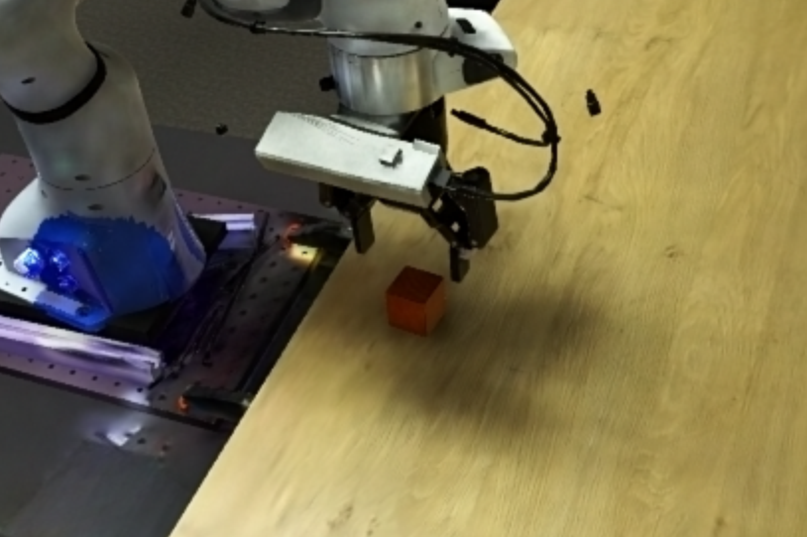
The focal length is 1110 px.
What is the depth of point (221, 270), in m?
1.166
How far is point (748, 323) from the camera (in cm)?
95.3
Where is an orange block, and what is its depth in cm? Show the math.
Position in the image: (421, 298)
Edge pixels: (405, 330), (425, 271)
Apparent span = √((425 - 405)² + (330 - 271)²) = 62 px
True span ≈ 5.4 cm
Distance = focal length · true span / apparent span = 1110 · 5.4 / 62 = 96.7 cm
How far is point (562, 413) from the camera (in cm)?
90.2
